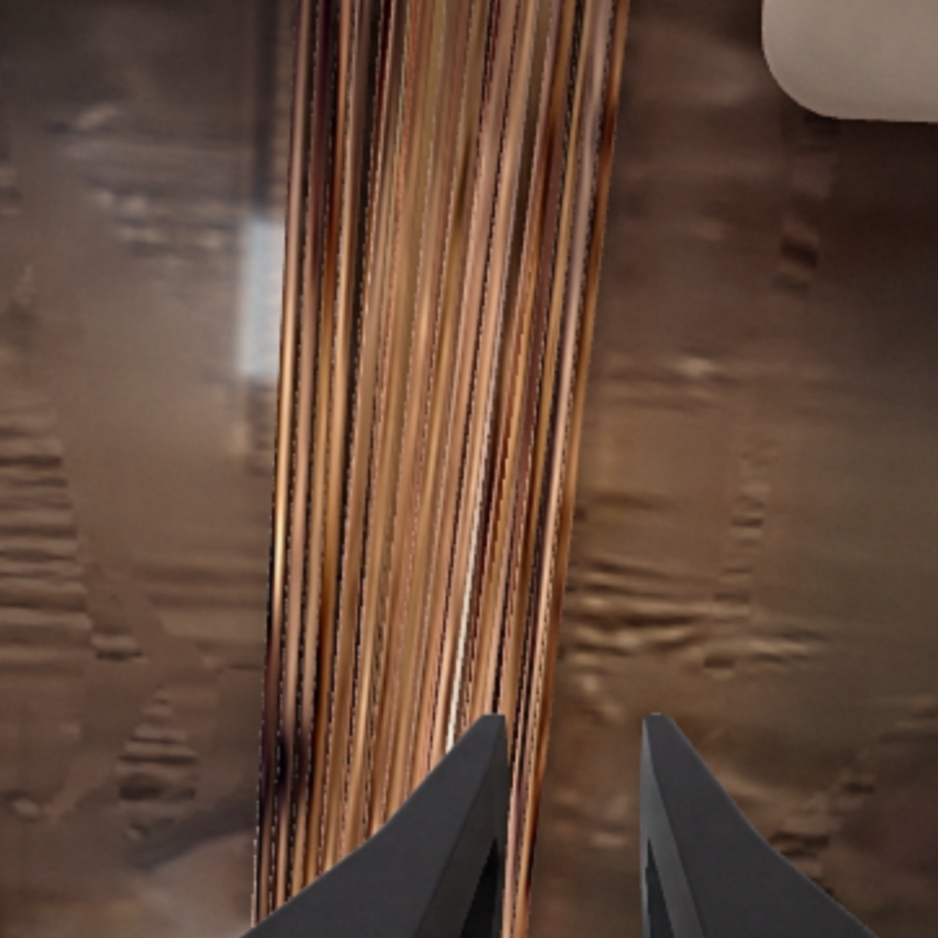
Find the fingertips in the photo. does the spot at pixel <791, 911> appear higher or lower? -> Lower.
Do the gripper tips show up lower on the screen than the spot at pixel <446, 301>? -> Yes.
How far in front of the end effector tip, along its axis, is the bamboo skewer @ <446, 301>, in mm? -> 81 mm.
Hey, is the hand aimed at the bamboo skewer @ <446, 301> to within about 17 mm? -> No.
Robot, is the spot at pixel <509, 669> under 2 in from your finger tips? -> No.
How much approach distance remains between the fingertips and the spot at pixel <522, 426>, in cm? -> 7.8 cm.
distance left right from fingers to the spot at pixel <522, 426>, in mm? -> Left by 11 mm.
